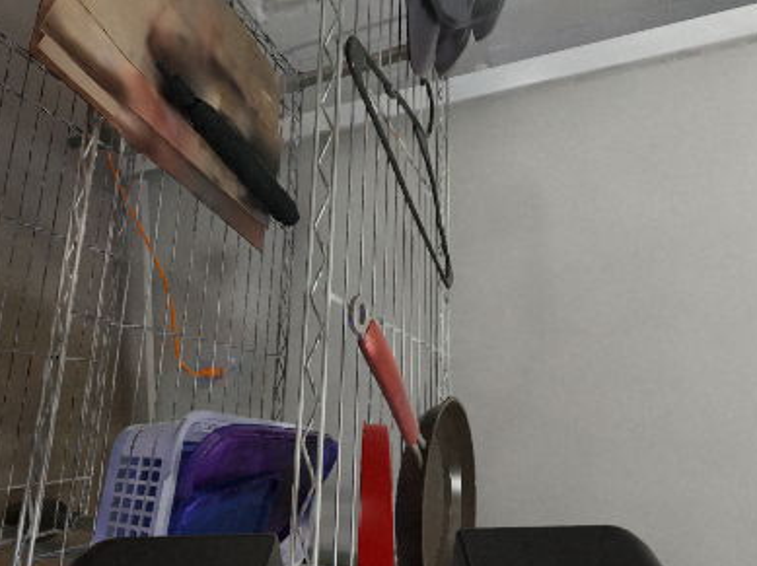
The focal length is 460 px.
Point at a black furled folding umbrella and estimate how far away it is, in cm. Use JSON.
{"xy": [267, 191], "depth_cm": 72.6}
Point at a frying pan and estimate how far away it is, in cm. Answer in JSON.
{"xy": [440, 459], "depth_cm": 63.4}
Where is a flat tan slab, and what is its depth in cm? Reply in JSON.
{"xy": [230, 41], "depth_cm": 72.2}
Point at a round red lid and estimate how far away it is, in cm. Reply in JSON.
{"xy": [372, 535], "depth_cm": 14.2}
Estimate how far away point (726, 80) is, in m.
0.84
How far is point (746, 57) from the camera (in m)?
0.83
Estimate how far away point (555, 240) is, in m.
0.93
